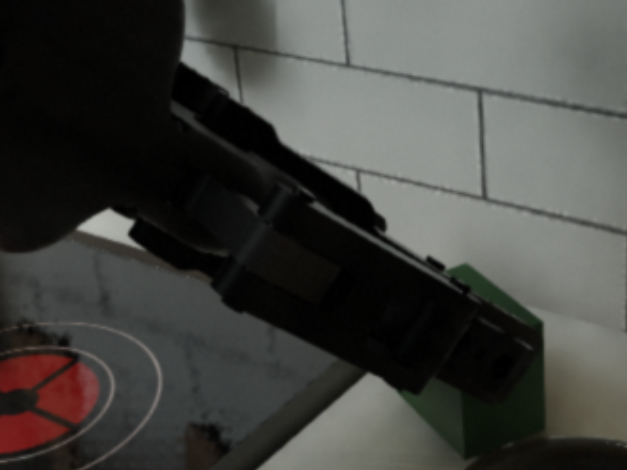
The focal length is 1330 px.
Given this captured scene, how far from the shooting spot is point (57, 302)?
1.507 ft

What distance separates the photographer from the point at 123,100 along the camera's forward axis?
0.859ft

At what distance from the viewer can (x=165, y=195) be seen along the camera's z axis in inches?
10.75

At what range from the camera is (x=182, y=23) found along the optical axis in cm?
27.5

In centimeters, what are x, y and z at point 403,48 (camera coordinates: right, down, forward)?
(2.8, -5.8, 41.8)

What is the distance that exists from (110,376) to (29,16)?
188 mm

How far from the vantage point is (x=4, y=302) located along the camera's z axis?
0.463 metres

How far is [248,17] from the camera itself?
17.85 inches

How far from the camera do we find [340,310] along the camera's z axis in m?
0.266

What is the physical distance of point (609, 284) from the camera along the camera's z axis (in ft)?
1.344

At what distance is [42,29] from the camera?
25.0cm

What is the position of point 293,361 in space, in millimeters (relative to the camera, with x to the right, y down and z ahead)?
(-6, 39, 412)

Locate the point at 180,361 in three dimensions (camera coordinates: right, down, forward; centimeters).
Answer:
(-4.2, 4.0, 41.9)

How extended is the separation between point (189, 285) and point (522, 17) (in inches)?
5.89
